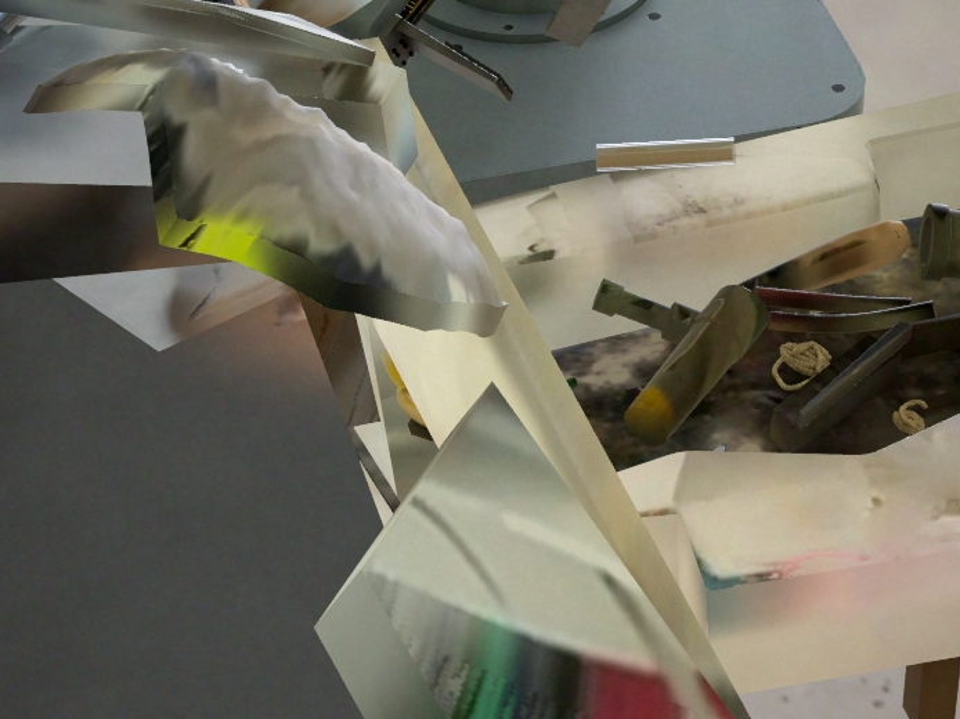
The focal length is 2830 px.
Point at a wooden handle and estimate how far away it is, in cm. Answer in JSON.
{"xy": [892, 235], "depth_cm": 204.0}
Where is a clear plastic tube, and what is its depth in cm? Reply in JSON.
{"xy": [681, 155], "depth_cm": 204.3}
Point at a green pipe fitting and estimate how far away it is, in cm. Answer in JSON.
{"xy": [951, 246], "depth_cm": 201.2}
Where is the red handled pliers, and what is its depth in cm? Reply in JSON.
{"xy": [884, 307], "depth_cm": 201.0}
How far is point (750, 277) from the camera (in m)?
2.04
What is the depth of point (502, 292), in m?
1.26
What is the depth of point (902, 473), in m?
1.79
